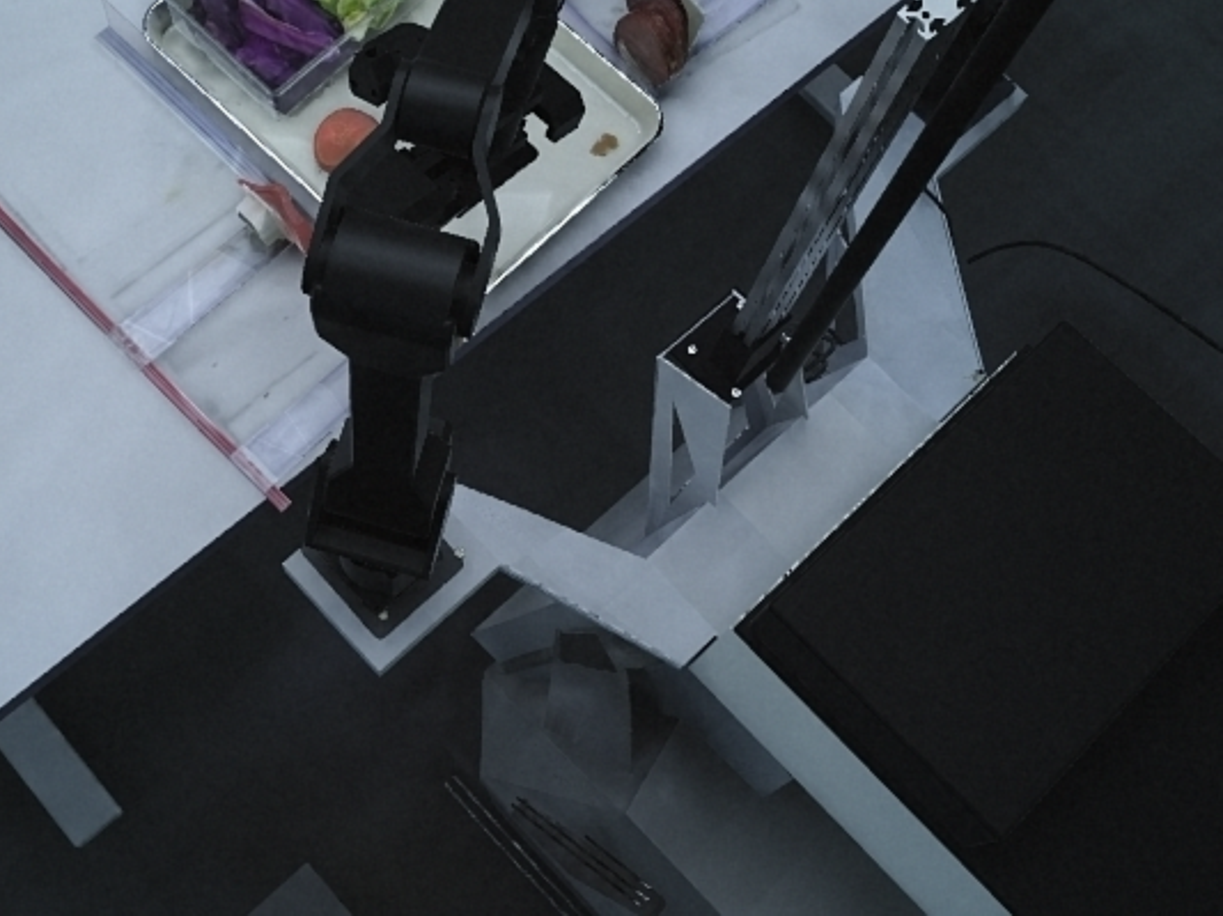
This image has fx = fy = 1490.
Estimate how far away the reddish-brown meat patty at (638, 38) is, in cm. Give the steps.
Physical span ≈ 6.3 cm
Edges: (624, 13), (662, 82)
Apparent span = √((662 − 624)² + (82 − 13)²) = 79 px
Depth = focal length × physical span ÷ apparent span = 1490 × 6.3 ÷ 79 = 118.8 cm
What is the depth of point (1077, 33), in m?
2.179
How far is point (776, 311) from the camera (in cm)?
101.4
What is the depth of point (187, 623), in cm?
181.8
